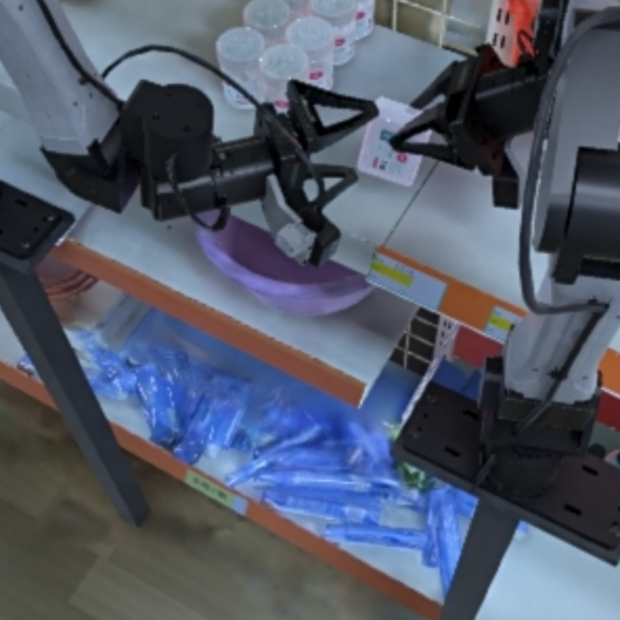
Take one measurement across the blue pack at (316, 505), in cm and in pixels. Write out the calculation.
Actual span ~ 21.2 cm
Edge pixels: (262, 497), (382, 515)
Span in the image = sqrt((382 - 262)**2 + (515 - 497)**2) = 121 px
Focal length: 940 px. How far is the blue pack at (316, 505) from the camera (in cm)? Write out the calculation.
Depth = focal length * actual span / span in the image = 940 * 21.2 / 121 = 164.7 cm
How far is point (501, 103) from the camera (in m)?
0.77
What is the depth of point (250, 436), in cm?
170.1
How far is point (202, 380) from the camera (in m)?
1.75
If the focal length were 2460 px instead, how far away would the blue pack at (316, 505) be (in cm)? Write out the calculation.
Depth = focal length * actual span / span in the image = 2460 * 21.2 / 121 = 431.0 cm
